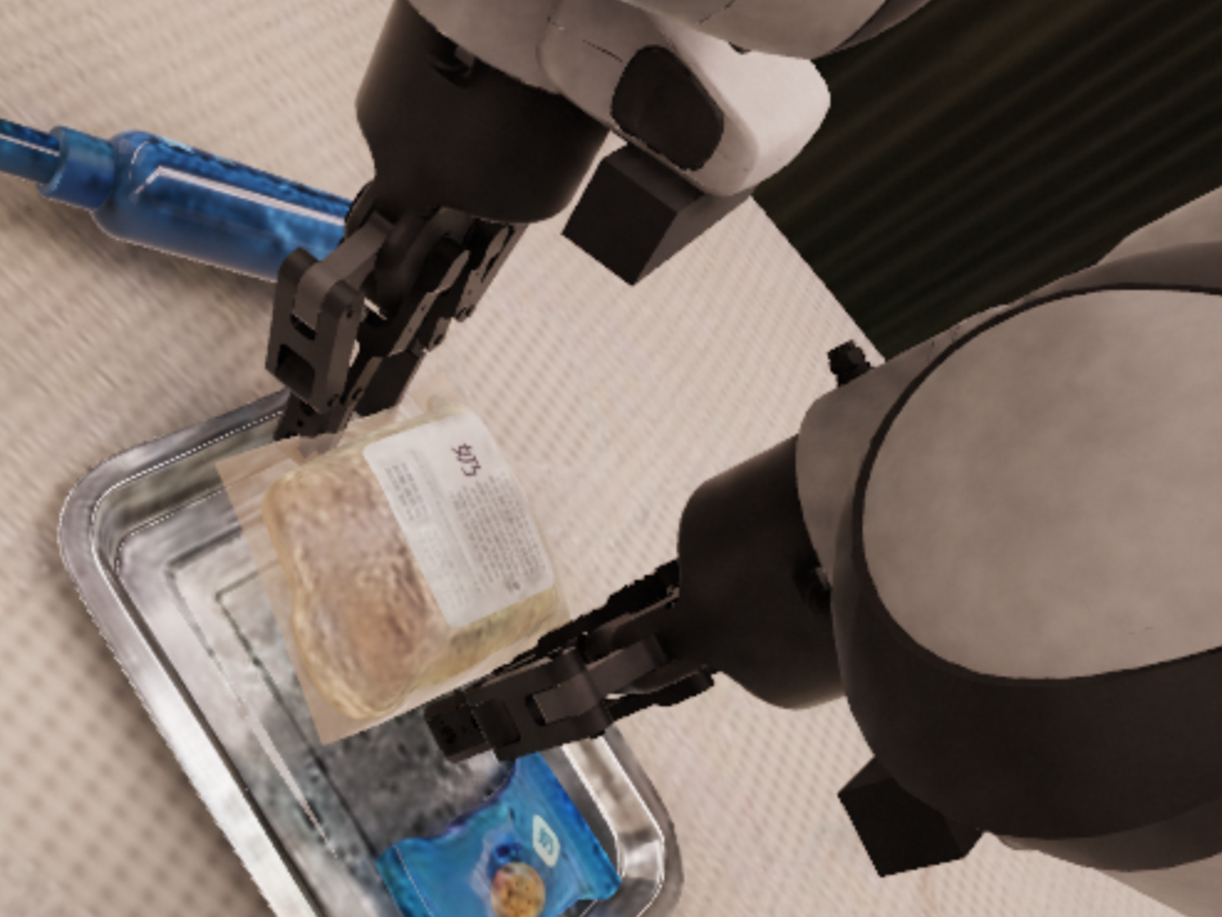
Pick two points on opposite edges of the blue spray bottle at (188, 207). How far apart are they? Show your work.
Real size: about 4.0 cm
Edge pixels: (175, 254), (204, 151)
Size in the image = sqrt((204 - 175)^2 + (254 - 151)^2) = 107 px
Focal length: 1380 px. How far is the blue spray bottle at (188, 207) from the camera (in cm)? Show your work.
Depth = focal length * real size / size in the image = 1380 * 4.0 / 107 = 51.6 cm
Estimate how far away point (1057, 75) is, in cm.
107.3
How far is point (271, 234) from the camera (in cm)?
53.1
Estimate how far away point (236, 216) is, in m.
0.520
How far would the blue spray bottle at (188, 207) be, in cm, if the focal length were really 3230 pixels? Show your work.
Depth = focal length * real size / size in the image = 3230 * 4.0 / 107 = 120.7 cm
